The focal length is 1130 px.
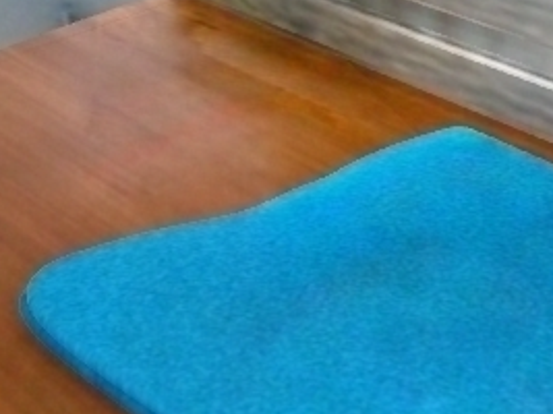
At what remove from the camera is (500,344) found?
194 millimetres

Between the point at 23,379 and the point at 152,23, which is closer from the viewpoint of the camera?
the point at 23,379

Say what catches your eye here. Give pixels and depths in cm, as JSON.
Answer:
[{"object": "blue folded cloth", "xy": [406, 410], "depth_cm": 18.0}]

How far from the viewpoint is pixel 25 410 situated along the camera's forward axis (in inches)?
7.57

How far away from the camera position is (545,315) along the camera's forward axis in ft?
0.658

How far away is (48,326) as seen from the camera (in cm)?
20.2

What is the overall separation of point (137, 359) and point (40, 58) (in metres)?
0.147

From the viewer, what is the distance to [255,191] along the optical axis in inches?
9.97

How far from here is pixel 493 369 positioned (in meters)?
0.188

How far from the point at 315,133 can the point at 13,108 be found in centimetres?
7.9

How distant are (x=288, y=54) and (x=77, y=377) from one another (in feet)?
0.464

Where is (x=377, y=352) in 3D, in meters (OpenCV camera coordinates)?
(0.017, 0.025, 0.193)

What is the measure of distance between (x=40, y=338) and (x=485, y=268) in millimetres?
83

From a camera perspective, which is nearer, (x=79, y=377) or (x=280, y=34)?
(x=79, y=377)

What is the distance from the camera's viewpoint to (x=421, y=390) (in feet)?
0.605

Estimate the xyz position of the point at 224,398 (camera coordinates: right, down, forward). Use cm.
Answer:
(-0.8, 3.1, 18.4)

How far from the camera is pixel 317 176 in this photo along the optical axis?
0.258 metres
